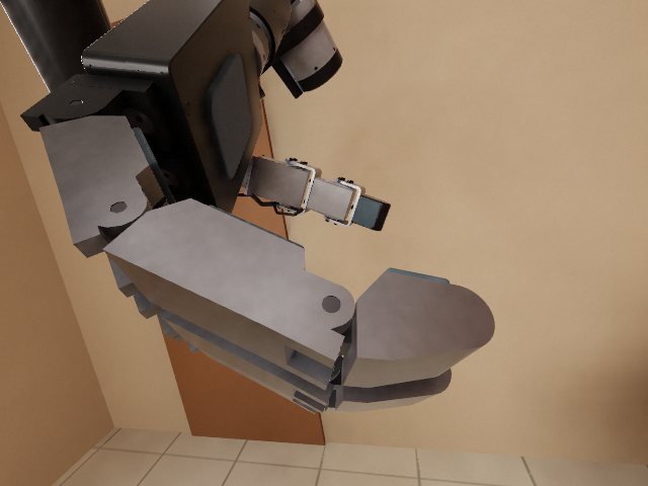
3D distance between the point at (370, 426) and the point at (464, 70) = 1587 mm
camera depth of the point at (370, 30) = 1059 mm
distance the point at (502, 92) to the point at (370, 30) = 514 mm
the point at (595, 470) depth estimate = 1207 mm
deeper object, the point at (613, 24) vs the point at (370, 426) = the point at (370, 426)
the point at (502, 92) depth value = 1013 mm
